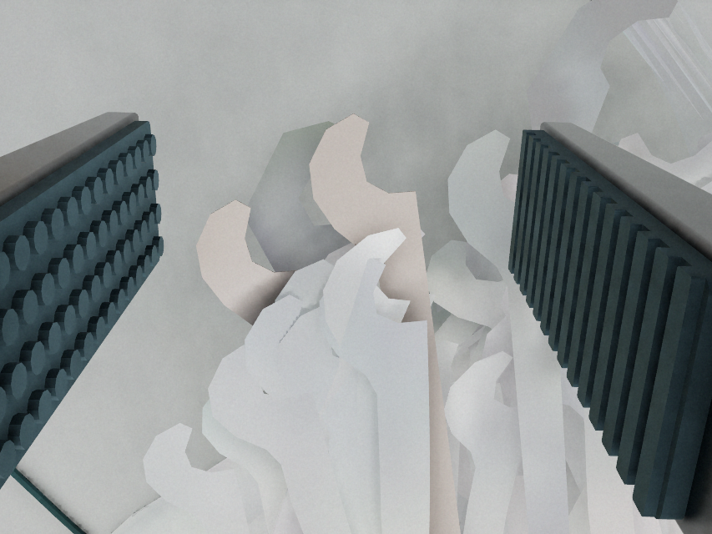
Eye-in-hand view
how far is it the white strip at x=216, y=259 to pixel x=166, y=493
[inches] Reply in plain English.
2.6 in
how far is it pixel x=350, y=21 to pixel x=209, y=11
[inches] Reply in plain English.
1.8 in
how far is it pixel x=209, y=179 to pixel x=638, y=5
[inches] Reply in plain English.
5.6 in
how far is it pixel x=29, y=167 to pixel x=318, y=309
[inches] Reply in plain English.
3.9 in
